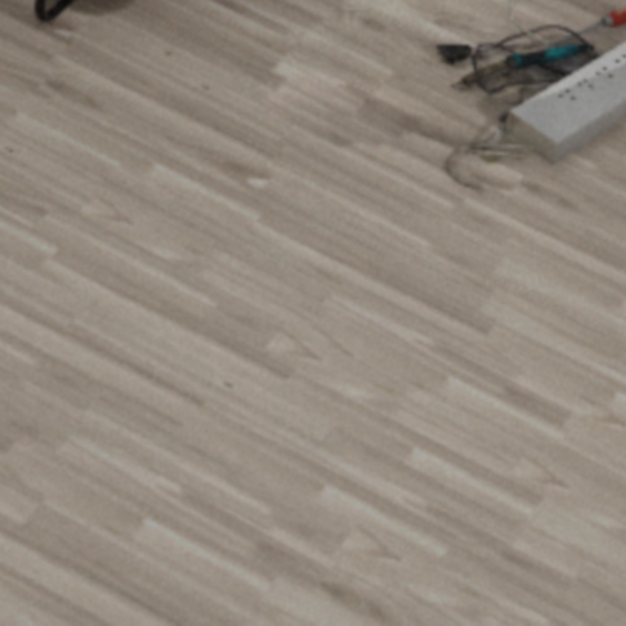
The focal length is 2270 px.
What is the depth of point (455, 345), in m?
3.168
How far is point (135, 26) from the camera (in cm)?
355.8
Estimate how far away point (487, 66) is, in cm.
368.1
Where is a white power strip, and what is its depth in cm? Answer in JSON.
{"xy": [617, 81], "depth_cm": 365.2}
